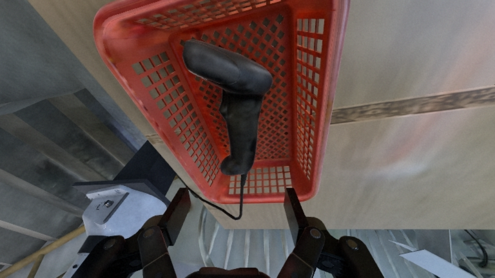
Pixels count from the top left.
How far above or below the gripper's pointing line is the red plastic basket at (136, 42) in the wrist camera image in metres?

About 0.127 meters up.

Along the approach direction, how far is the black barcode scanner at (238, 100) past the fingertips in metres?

0.045 meters from the fingertips.

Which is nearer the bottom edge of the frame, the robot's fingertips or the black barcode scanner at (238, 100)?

The robot's fingertips are closer to the bottom edge than the black barcode scanner at (238, 100).

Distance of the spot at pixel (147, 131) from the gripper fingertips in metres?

My estimate: 0.221 meters.

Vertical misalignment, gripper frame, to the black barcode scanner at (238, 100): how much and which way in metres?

0.076 meters up.

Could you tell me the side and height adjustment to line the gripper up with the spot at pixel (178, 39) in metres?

Needs 0.069 meters left and 0.137 meters up to point at the spot at pixel (178, 39).

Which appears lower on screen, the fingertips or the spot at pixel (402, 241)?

The spot at pixel (402, 241) is lower in the image.

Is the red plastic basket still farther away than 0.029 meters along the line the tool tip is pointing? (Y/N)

Y.

